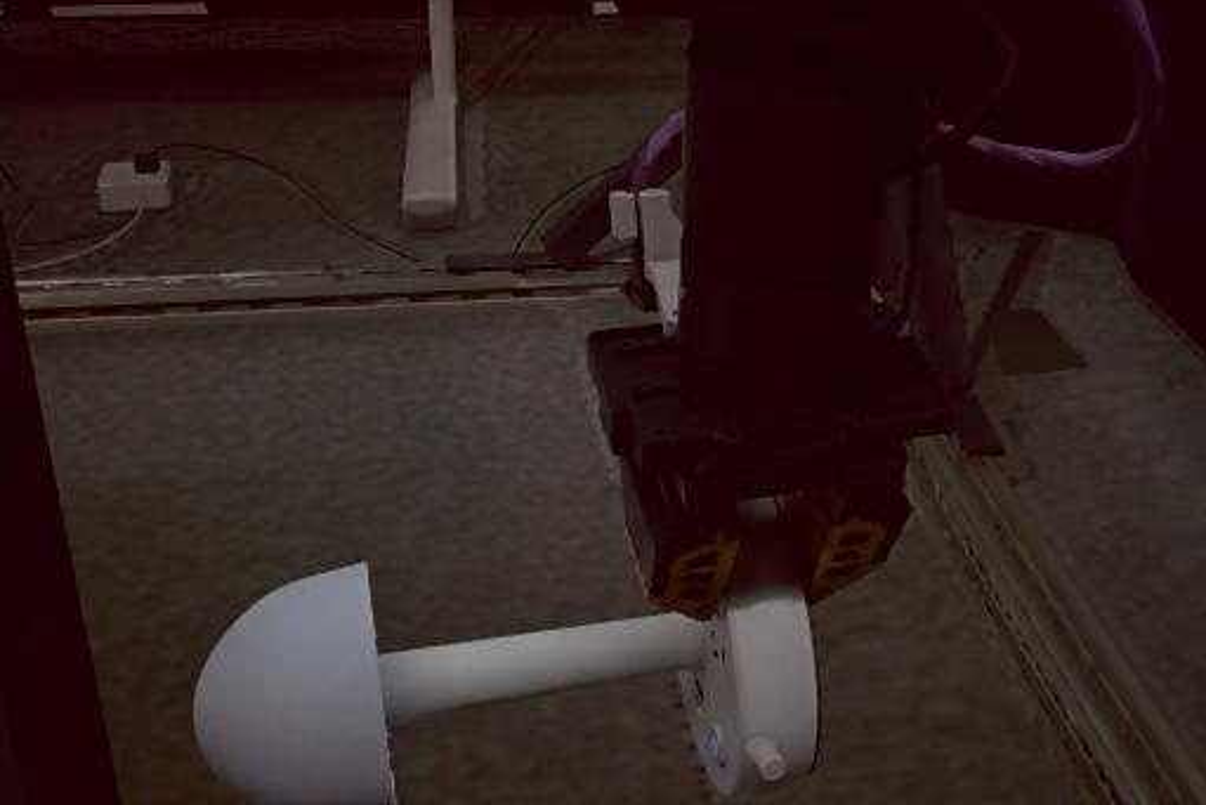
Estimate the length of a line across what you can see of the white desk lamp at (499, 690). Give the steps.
Real size ≈ 20.1 cm
Edges: (198, 740), (816, 639)
Size in the image = √((816 − 198)² + (740 − 639)²) = 626 px
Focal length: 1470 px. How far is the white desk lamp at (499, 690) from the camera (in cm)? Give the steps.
Distance from the camera = focal length × real size / size in the image = 1470 × 20.1 / 626 = 47.2 cm
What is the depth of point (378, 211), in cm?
157.3
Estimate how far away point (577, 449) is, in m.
1.145
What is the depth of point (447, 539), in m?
1.027
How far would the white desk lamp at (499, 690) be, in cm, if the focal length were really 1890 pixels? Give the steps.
Distance from the camera = focal length × real size / size in the image = 1890 × 20.1 / 626 = 60.7 cm
